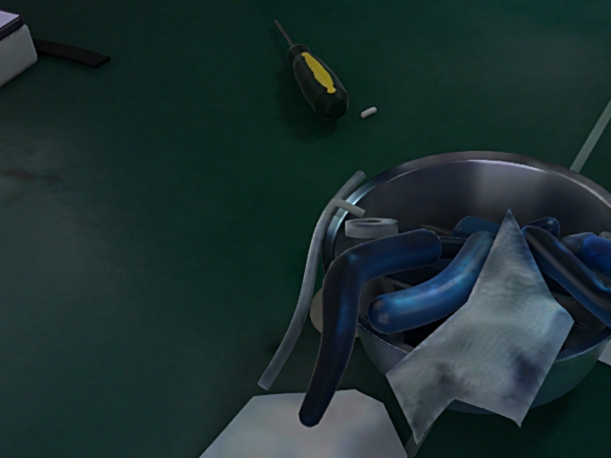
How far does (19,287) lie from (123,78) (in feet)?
0.706

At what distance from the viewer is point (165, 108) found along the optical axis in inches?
24.21

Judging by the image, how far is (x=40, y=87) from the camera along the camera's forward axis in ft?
2.136

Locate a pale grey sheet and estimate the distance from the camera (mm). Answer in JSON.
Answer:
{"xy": [495, 323], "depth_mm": 348}

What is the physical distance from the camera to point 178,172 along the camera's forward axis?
0.557 m

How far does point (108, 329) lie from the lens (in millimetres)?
459

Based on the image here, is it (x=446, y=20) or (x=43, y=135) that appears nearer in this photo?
(x=43, y=135)

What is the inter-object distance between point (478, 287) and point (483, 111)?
0.788ft

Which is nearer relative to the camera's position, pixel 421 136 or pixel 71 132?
pixel 421 136

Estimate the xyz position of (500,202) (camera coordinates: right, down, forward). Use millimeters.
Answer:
(98, -13, 449)

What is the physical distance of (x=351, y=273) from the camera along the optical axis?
1.188 feet

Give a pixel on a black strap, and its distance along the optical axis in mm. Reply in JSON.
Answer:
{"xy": [77, 55], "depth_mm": 674}

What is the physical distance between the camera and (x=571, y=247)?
386 mm

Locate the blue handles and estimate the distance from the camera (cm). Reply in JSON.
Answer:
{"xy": [392, 316], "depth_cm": 34.8}

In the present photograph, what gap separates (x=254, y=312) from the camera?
0.459m

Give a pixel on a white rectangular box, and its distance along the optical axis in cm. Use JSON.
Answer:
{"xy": [22, 49], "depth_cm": 66.0}

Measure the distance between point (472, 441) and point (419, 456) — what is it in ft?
0.079

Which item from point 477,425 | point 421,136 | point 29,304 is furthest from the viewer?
point 421,136

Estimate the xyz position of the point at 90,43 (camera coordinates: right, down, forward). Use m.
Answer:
(-0.166, -0.144, 0.696)

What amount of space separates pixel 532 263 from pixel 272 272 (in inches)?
6.08

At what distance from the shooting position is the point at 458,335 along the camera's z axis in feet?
1.133
